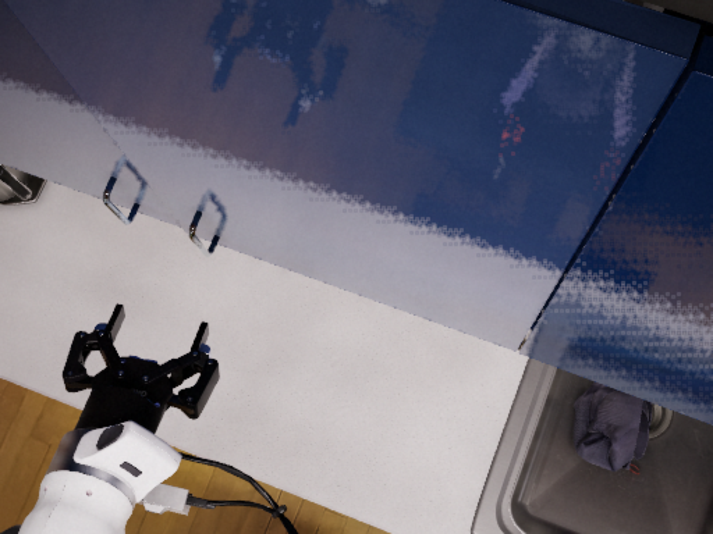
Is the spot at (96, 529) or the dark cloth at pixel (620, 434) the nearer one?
The spot at (96, 529)
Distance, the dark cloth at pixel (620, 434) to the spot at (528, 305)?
Approximately 894 millimeters
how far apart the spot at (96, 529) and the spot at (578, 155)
Approximately 562 millimeters
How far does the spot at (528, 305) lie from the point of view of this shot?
Approximately 1034 millimeters
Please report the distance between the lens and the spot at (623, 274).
Approximately 812 millimeters
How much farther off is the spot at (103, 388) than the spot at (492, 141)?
Approximately 380 millimeters
